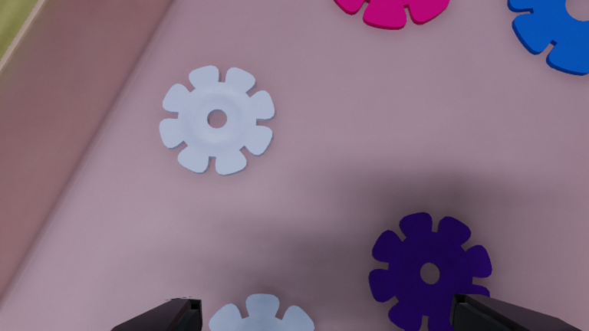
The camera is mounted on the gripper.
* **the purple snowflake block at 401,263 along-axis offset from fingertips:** 1.9 inches
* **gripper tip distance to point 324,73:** 3.3 inches
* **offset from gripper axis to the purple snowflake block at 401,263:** Right: 0.8 inches, then down: 0.8 inches
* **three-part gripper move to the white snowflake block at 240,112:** Left: 0.8 inches, then up: 0.6 inches, then forward: 2.8 inches
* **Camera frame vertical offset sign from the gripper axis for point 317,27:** Up
